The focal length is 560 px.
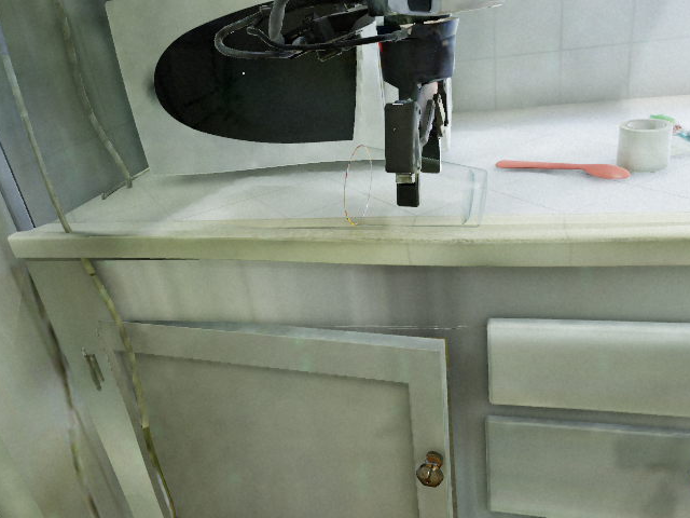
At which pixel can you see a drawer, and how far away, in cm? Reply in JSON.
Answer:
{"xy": [516, 346], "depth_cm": 59.1}

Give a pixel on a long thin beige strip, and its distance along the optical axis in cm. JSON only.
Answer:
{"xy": [32, 141], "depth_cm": 67.0}

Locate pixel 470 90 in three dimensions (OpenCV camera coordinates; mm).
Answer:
(229, -308, 1018)

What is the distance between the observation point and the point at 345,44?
0.424m

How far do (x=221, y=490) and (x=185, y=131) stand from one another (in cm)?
53.5

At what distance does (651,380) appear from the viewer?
56.9 cm

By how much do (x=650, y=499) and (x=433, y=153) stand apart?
18.46 inches

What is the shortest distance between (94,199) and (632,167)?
0.732 m

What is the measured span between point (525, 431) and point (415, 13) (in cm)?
46.9

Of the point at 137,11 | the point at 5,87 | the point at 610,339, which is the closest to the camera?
the point at 610,339

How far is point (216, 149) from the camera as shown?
80.9cm

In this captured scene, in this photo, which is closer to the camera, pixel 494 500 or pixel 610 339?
pixel 610 339

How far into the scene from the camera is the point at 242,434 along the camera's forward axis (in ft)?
2.490

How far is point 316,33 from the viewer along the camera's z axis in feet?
1.523

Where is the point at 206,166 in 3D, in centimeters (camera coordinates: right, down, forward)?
(-20.7, -13.7, 82.6)

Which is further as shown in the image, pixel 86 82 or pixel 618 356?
pixel 86 82

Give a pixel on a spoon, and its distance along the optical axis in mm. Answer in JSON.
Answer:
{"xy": [608, 171], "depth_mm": 637}

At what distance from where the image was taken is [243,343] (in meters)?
0.672

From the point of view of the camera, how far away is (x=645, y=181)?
0.616 metres

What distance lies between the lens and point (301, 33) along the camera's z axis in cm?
47.2
